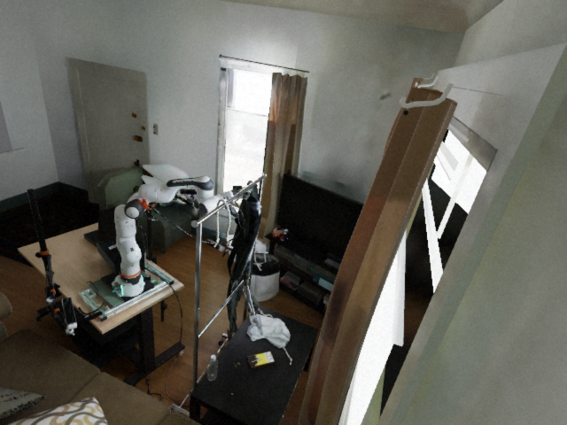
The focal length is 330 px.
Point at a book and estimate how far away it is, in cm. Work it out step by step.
Position in the image: (254, 361)
Endpoints: (249, 362), (272, 357)
Size in the image = √((272 - 249)² + (362 - 357)²) = 24 px
True size ≈ 17.0 cm
Depth = focal length × true size / size in the image = 330 × 17.0 / 24 = 233.8 cm
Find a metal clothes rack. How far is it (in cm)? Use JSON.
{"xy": [198, 258], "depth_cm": 159.4}
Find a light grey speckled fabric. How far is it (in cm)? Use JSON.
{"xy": [12, 405], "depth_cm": 166.2}
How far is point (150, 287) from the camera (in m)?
2.261
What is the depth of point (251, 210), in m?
2.100
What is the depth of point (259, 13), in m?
3.086
